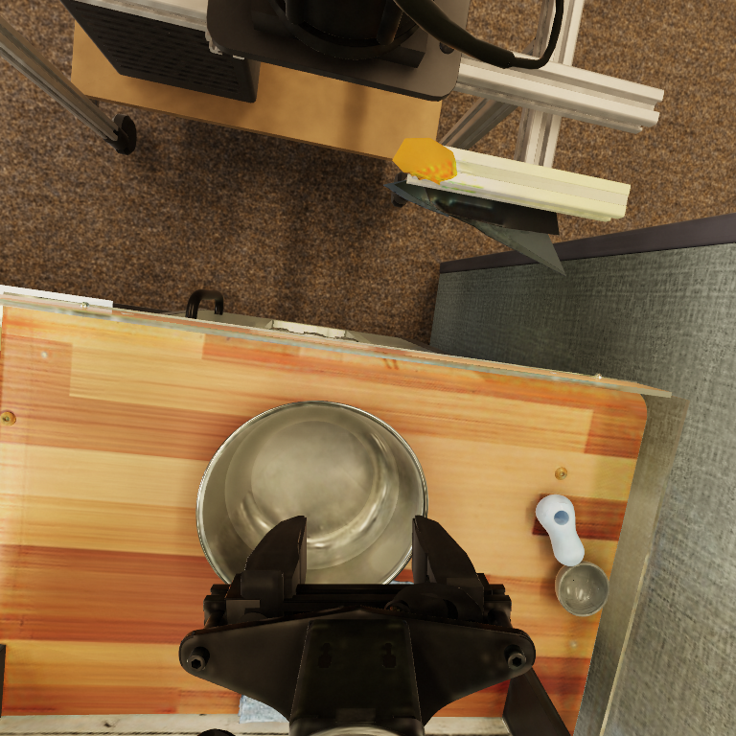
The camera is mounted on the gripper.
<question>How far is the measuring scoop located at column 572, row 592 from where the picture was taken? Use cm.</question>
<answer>32.2 centimetres</answer>
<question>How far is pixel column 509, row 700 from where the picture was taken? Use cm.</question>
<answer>32.8 centimetres</answer>
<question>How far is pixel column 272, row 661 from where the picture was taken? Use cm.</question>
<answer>13.4 centimetres</answer>
